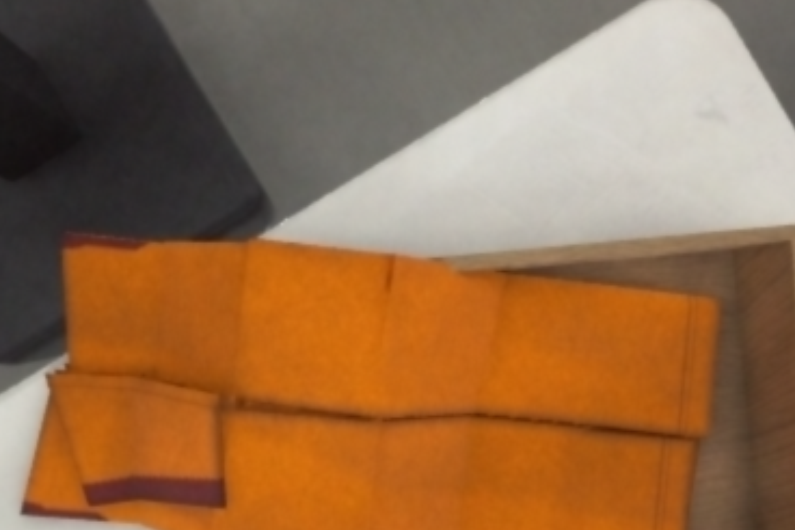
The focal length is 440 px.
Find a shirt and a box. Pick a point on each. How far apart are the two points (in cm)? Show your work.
Shirt: at (588, 383), depth ~ 25.4 cm
Box: at (744, 494), depth ~ 26.6 cm
Gap across the image ~ 12.2 cm
Depth gap = 26.6 - 25.4 = 1.2 cm
Distance = sqrt(gap across the image**2 + depth gap**2) = sqrt(12.2**2 + 1.2**2) = 12.3 cm
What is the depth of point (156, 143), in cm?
74.1
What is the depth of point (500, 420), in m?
0.26
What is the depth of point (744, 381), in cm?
26.5
